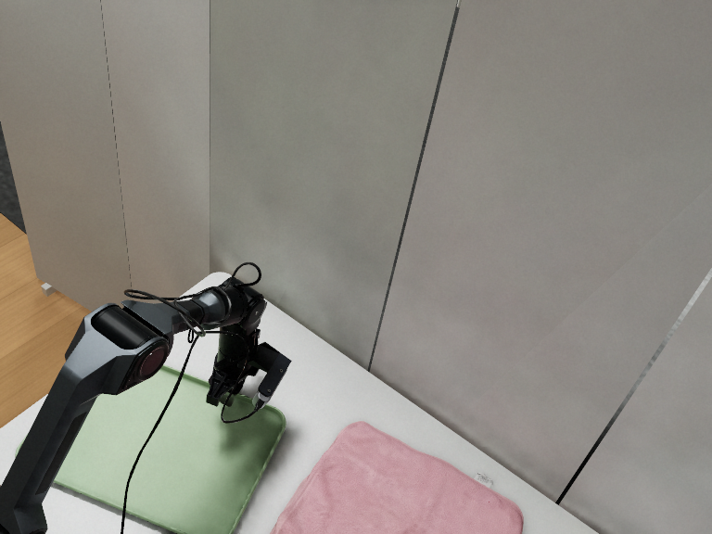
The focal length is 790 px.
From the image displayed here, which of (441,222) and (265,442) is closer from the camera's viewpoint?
(441,222)

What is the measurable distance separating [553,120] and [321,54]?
359 mm

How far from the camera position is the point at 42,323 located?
235.3cm

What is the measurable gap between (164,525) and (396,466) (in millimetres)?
382

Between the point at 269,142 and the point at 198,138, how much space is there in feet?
0.65

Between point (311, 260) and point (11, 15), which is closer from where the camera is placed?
point (311, 260)

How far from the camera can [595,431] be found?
119.6cm

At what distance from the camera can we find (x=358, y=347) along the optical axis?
4.780 feet

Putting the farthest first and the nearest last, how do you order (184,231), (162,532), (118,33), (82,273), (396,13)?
1. (82,273)
2. (184,231)
3. (118,33)
4. (162,532)
5. (396,13)

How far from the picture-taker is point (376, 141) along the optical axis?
1148 millimetres

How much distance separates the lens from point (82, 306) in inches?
95.09

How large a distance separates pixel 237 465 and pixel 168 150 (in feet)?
2.14

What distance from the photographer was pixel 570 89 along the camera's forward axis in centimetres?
91.8

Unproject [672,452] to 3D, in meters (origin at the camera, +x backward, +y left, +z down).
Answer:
(-1.128, -0.452, 0.265)

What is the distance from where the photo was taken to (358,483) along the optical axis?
50.68 inches

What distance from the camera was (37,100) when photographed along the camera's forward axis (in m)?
1.86

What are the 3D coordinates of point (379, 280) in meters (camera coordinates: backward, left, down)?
(-1.314, -0.039, 0.022)

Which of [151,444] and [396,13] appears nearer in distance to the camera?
[396,13]

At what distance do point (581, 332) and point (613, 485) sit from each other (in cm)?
29.2

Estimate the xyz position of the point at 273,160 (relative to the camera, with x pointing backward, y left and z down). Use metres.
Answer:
(-1.324, 0.139, -0.178)

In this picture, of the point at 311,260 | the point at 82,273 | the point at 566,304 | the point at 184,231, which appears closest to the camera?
the point at 566,304

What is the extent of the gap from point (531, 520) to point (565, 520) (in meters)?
0.06

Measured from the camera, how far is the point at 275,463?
1.31 meters
